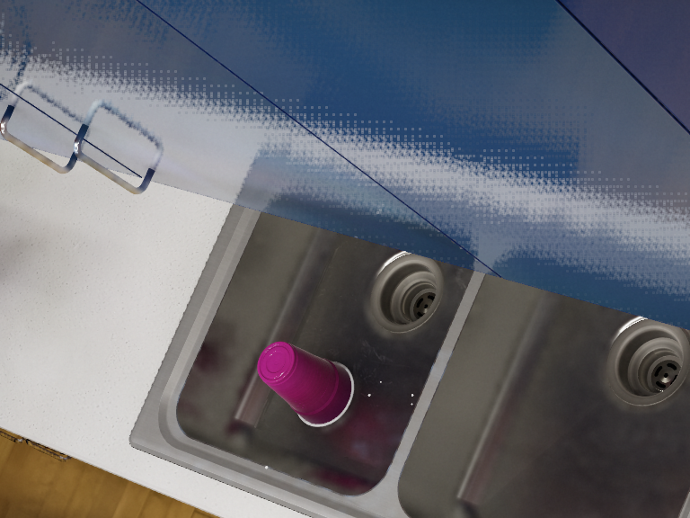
1. Is pixel x=676, y=244 nearer than 0.61 meters to the camera or not?
No
2. How far is the purple plastic cup near x=301, y=373 from where the picture was taken?
Around 2.73 meters
3. in the picture how much farther away pixel x=191, y=453 is than pixel x=596, y=227
Around 1.19 meters
4. distance camera pixel x=176, y=332
Around 2.84 meters
5. I want the one farther from the camera, pixel x=664, y=336 or pixel x=4, y=311.
Pixel x=4, y=311
6. What is the depth value of pixel x=392, y=293?
Around 2.87 meters
